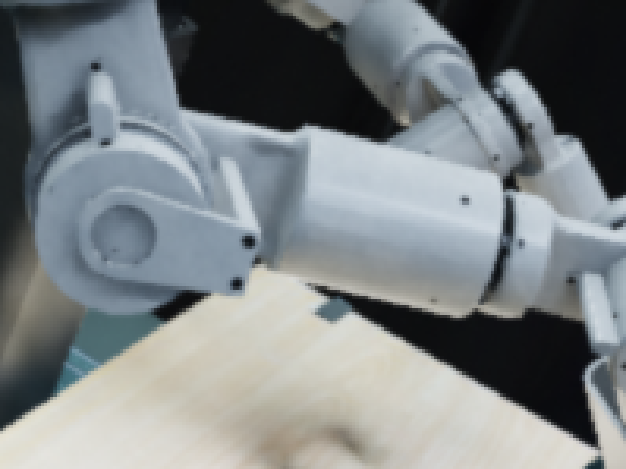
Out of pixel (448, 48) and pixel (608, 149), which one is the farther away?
Pixel (608, 149) is further.

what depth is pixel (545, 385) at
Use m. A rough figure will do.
About 2.4 m.

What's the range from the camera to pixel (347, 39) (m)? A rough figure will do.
The camera is 1.3 m from pixel (347, 39).

